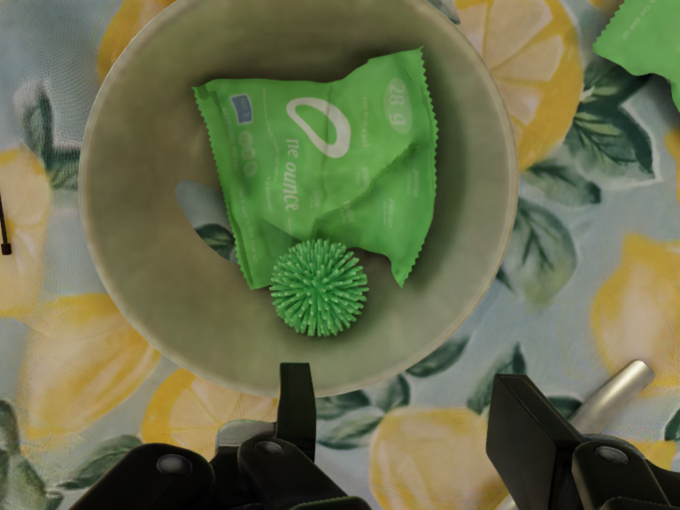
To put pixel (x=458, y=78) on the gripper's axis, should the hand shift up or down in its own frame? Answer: In the tool frame, the vertical direction toward pixel (x=458, y=78) is up.
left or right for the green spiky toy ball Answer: Left, judging by the image.
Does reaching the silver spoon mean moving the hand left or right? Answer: Should be right.
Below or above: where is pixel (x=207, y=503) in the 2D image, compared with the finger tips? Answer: In the 2D image, pixel (x=207, y=503) is below the finger tips.
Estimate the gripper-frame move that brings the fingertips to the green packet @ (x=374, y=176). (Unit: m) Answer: Measured from the fingertips in the gripper frame, the green packet @ (x=374, y=176) lies 0.006 m right, 0.043 m up and 0.100 m forward.
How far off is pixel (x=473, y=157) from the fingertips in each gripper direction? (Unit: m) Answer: I'd say 0.040 m right, 0.051 m up and 0.092 m forward.
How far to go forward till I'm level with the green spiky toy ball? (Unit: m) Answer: 0.087 m ahead.
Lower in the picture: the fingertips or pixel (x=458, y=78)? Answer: The fingertips are lower in the picture.
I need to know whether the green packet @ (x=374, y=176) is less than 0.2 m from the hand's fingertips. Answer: yes
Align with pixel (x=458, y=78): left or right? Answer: Right, I think.
